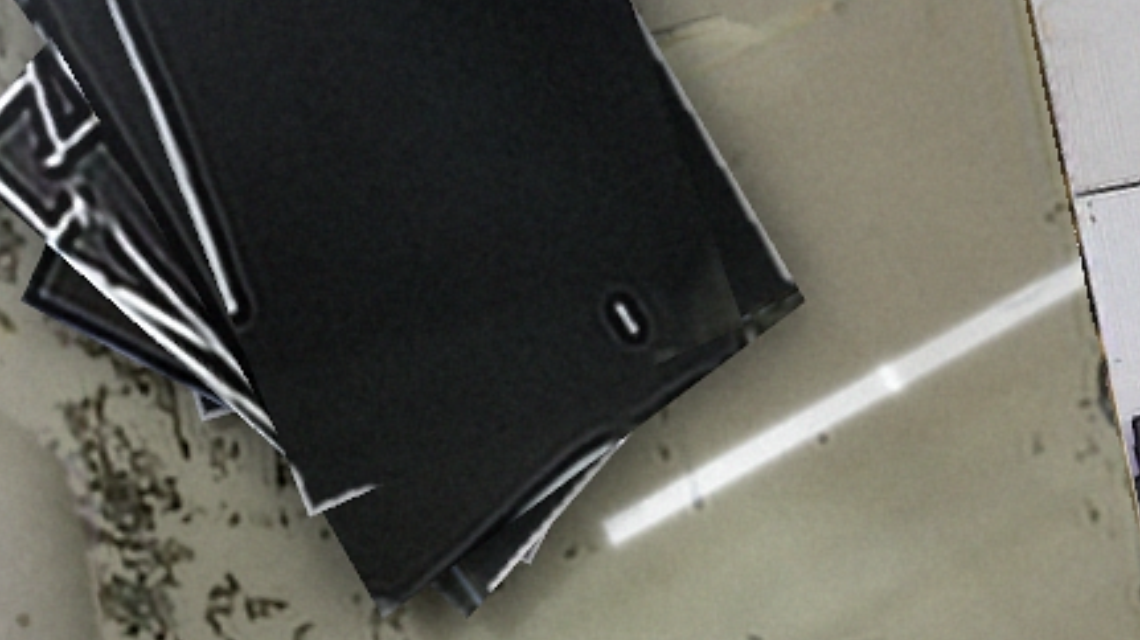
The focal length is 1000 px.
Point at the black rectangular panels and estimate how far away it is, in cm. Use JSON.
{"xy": [358, 40], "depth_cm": 15.8}
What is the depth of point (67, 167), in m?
0.163
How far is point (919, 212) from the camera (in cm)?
17.2
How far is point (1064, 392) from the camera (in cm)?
17.5
